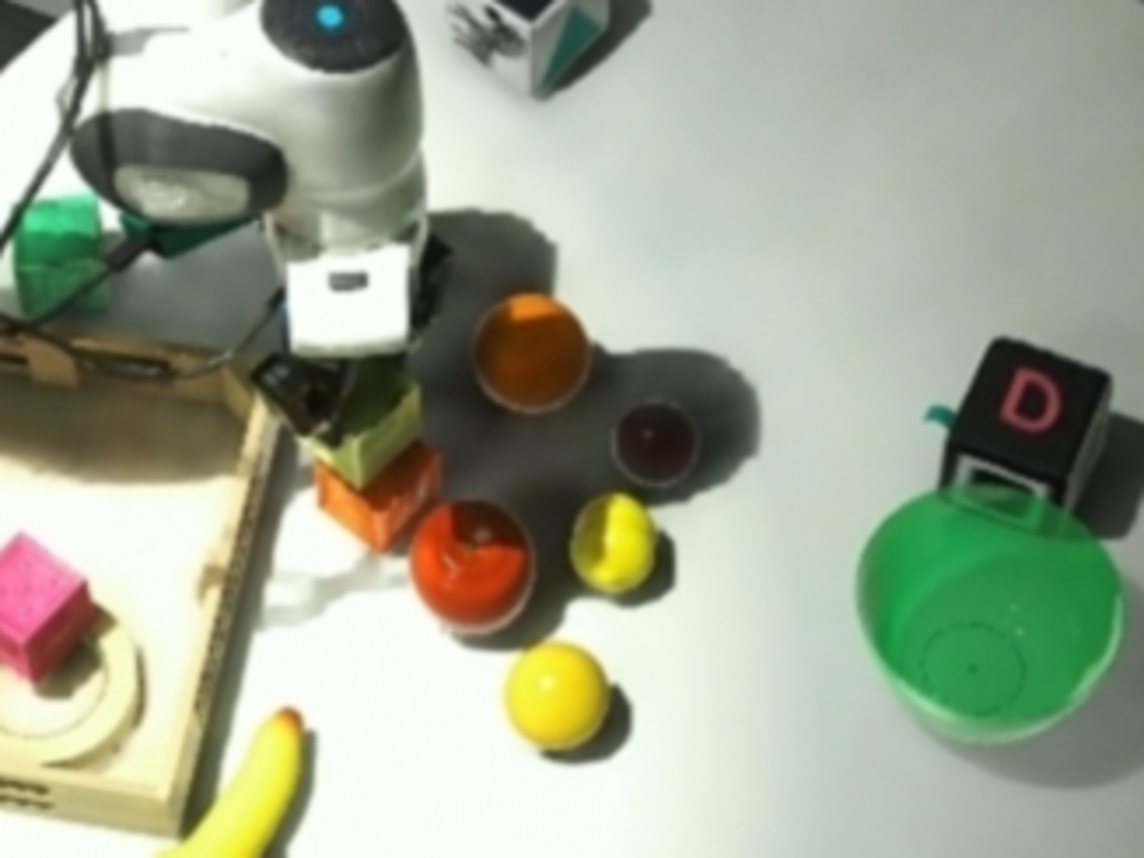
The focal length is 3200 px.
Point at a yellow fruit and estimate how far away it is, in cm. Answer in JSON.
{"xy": [554, 681], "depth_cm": 178.8}
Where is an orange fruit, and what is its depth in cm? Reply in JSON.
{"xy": [509, 355], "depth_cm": 190.3}
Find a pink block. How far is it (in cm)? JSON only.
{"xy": [8, 600], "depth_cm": 180.9}
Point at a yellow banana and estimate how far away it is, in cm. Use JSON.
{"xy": [278, 761], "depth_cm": 178.9}
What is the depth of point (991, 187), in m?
2.038
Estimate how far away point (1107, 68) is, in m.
2.088
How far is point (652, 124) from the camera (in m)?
2.073
